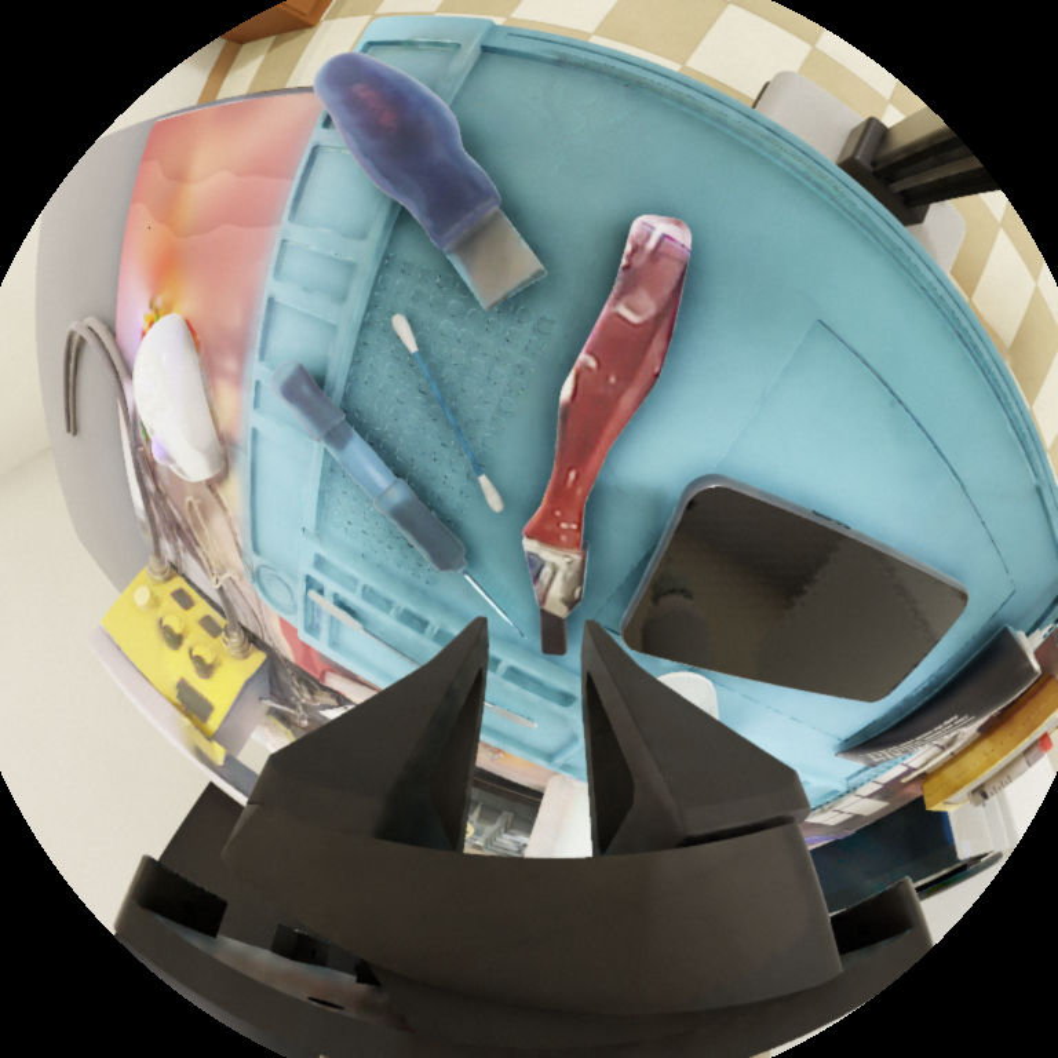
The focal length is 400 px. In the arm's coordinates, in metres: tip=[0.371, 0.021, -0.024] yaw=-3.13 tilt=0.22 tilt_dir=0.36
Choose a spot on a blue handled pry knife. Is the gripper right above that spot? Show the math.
Blue handled pry knife: pixel (419, 134)
Going straight down, the gripper lands at: (553, 578)
Error right in the image ≈ -0.038 m
Error up in the image ≈ 0.139 m
Image right, in the arm's axes = (cos(yaw), sin(yaw)) = (cos(-3.13), sin(-3.13)) = (-1.000, -0.012)
Image up, in the arm's axes = (-sin(yaw), cos(yaw)) = (0.012, -1.000)
Move = error right × image right + error up × image up = -0.038 × (-1.000, -0.012) + 0.139 × (0.012, -1.000) = (0.040, -0.139) m
Goal = tip + move = (0.371, 0.021) + (0.040, -0.139) = (0.411, -0.118) m
Distance to move = √(0.040² + (-0.139)²) = 0.145 m
Lined up (within 0.02 m)? 0.145 ≥ 0.02, so no
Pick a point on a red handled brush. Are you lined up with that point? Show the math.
Red handled brush: pixel (644, 281)
Going straight down, the gripper lands at: (553, 578)
Error right in the image ≈ 0.019 m
Error up in the image ≈ 0.095 m
Image right, in the arm's axes = (cos(yaw), sin(yaw)) = (cos(-3.13), sin(-3.13)) = (-1.000, -0.012)
Image up, in the arm's axes = (-sin(yaw), cos(yaw)) = (0.012, -1.000)
Move = error right × image right + error up × image up = 0.019 × (-1.000, -0.012) + 0.095 × (0.012, -1.000) = (-0.018, -0.095) m
Goal = tip + move = (0.371, 0.021) + (-0.018, -0.095) = (0.353, -0.074) m
Distance to move = √((-0.018)² + (-0.095)²) = 0.097 m
Lined up (within 0.02 m)? 0.097 ≥ 0.02, so no
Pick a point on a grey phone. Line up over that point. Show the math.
Grey phone: pixel (802, 624)
Going straight down, the gripper lands at: (553, 578)
Error right in the image ≈ 0.097 m
Error up in the image ≈ -0.009 m
Image right, in the arm's axes = (cos(yaw), sin(yaw)) = (cos(-3.13), sin(-3.13)) = (-1.000, -0.012)
Image up, in the arm's axes = (-sin(yaw), cos(yaw)) = (0.012, -1.000)
Move = error right × image right + error up × image up = 0.097 × (-1.000, -0.012) + (-0.009) × (0.012, -1.000) = (-0.097, 0.008) m
Goal = tip + move = (0.371, 0.021) + (-0.097, 0.008) = (0.274, 0.029) m
Distance to move = √((-0.097)² + 0.008²) = 0.097 m
Lined up before moving (within 0.02 m)? 0.097 ≥ 0.02, so no
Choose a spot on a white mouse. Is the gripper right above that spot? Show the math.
White mouse: pixel (171, 433)
Going straight down, the gripper lands at: (553, 578)
Error right in the image ≈ -0.191 m
Error up in the image ≈ 0.051 m
Image right, in the arm's axes = (cos(yaw), sin(yaw)) = (cos(-3.13), sin(-3.13)) = (-1.000, -0.012)
Image up, in the arm's axes = (-sin(yaw), cos(yaw)) = (0.012, -1.000)
Move = error right × image right + error up × image up = -0.191 × (-1.000, -0.012) + 0.051 × (0.012, -1.000) = (0.192, -0.049) m
Goal = tip + move = (0.371, 0.021) + (0.192, -0.049) = (0.563, -0.028) m
Distance to move = √(0.192² + (-0.049)²) = 0.198 m
Lined up (within 0.02 m)? 0.198 ≥ 0.02, so no
